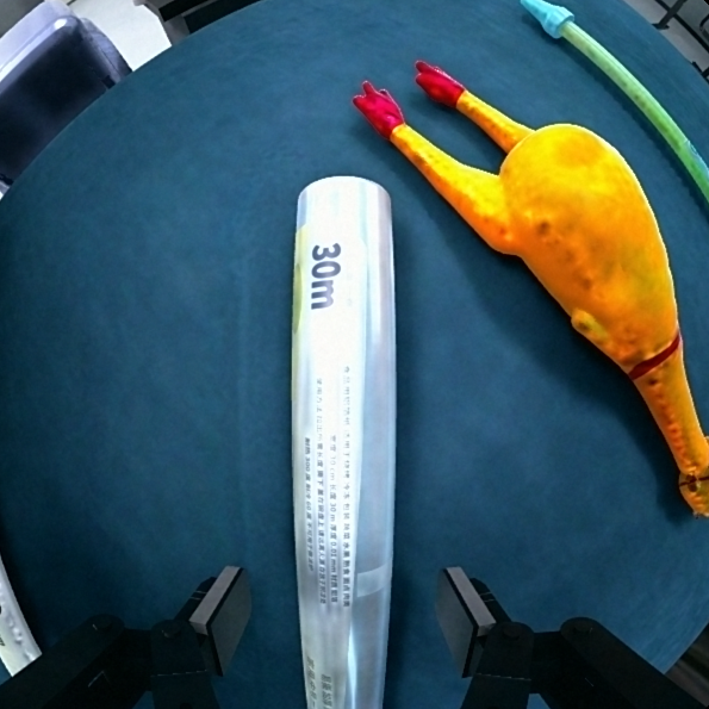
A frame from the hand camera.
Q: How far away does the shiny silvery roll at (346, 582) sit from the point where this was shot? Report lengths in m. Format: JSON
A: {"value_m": 0.103}
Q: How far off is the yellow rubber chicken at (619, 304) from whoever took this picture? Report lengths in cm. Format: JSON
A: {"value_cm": 10.6}
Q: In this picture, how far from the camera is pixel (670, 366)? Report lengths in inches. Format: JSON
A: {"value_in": 4.5}
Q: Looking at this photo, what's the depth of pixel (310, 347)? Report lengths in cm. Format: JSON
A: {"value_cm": 11.2}
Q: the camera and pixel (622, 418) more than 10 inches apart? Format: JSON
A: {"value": false}
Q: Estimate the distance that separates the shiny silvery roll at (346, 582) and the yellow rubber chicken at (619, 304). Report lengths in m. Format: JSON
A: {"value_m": 0.144}
